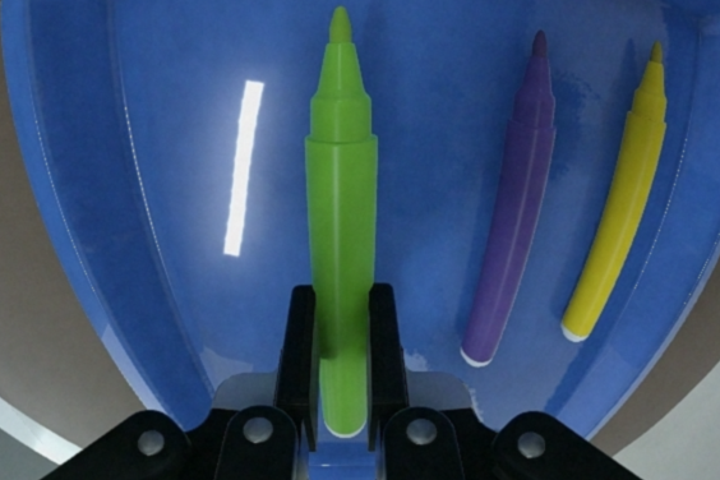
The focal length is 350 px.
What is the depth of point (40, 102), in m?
0.07
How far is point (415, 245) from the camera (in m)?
0.12
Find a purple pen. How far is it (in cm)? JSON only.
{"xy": [532, 100], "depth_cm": 8.3}
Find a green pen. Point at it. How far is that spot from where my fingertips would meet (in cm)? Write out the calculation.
Where the fingertips would meet: at (343, 312), depth ≈ 9.3 cm
Green pen: at (335, 104), depth ≈ 6.3 cm
Forward = object depth − fingertip depth = 6.3 − 9.3 = -3.0 cm
Right of the fingertips ≈ -0.1 cm
Down from the fingertips ≈ -4.7 cm
Total distance = √(forward² + right² + down²) = √((-3.0)² + (-0.1)² + (-4.7)²) = 5.6 cm
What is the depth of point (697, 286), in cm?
9.8
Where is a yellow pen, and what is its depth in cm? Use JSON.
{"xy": [605, 253], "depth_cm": 10.7}
